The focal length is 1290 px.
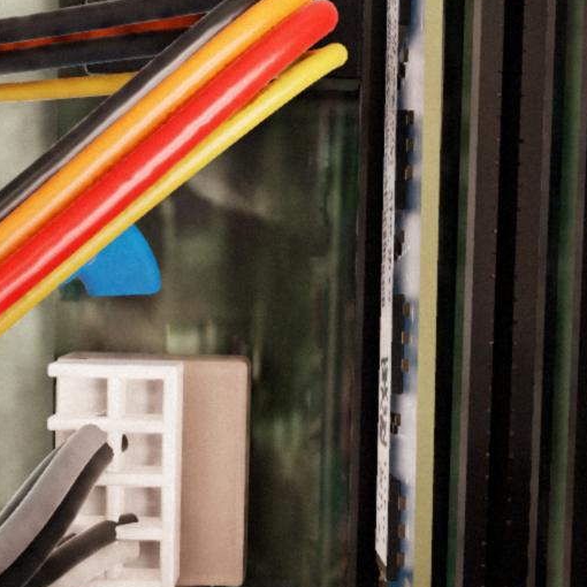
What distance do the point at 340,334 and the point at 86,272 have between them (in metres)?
0.03

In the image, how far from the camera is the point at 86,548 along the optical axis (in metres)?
0.11

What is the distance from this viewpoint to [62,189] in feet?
0.26

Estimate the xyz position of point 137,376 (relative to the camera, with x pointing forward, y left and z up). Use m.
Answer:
(0.115, 0.014, -0.007)

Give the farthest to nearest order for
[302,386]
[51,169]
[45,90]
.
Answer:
[302,386], [45,90], [51,169]

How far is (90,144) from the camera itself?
0.08 metres

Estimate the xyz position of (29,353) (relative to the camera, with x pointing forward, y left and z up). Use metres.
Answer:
(0.136, 0.028, -0.006)

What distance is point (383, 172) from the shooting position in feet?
0.40

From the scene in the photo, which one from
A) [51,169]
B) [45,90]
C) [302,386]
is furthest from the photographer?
[302,386]

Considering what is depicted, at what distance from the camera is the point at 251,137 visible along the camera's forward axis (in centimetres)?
13.0

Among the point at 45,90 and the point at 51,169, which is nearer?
the point at 51,169

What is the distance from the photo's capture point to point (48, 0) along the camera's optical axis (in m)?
0.14

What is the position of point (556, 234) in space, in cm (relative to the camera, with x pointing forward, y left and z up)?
(13.0, -2.6, 0.6)

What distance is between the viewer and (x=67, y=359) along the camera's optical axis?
0.12 metres

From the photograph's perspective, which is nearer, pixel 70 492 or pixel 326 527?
pixel 70 492

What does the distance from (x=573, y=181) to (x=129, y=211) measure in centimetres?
5.7

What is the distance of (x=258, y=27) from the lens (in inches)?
3.26

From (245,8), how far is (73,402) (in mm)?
49

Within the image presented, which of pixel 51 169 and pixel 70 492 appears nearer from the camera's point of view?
pixel 51 169

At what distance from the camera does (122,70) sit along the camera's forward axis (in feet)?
0.40

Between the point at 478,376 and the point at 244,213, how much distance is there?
28mm

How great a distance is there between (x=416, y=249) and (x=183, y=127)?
0.03 m

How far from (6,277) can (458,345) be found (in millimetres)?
59
